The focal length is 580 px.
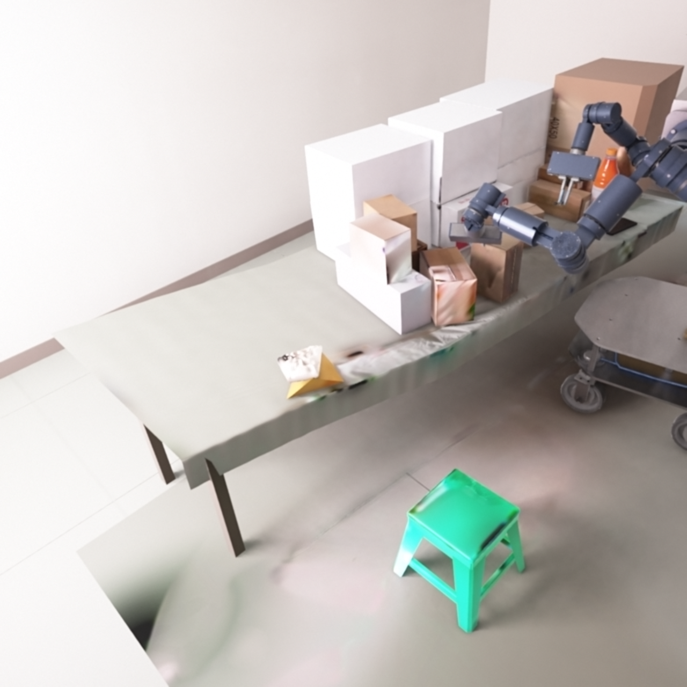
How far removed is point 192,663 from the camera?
1.627 meters

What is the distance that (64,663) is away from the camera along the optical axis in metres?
1.651

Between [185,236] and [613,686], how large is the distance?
8.878 ft

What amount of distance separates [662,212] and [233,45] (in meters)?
2.187

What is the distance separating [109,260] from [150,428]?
1532 millimetres

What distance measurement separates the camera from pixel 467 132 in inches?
87.37

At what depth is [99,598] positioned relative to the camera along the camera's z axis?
5.922 feet

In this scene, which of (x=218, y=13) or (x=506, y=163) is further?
(x=218, y=13)

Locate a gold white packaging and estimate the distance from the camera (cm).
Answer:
(322,373), 172.2 cm

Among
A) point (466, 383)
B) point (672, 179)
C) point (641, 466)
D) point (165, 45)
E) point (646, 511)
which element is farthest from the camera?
point (165, 45)

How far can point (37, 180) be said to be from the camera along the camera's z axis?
2.531 metres

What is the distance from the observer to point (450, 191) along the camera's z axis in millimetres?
2307

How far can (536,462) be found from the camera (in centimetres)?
211.6

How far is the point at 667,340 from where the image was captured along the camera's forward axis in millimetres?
1995

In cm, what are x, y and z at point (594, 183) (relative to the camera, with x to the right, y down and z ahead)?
(106.0, -67.7, 245.4)

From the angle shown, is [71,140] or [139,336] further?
[71,140]

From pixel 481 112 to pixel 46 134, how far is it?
1826mm

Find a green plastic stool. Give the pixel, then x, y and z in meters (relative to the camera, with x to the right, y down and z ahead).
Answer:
(472, 530), at (0.349, 0.508, 1.579)

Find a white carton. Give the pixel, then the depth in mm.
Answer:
[362, 169], 2059 mm

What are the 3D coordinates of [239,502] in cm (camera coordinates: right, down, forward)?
(-37.1, 56.6, 206.5)
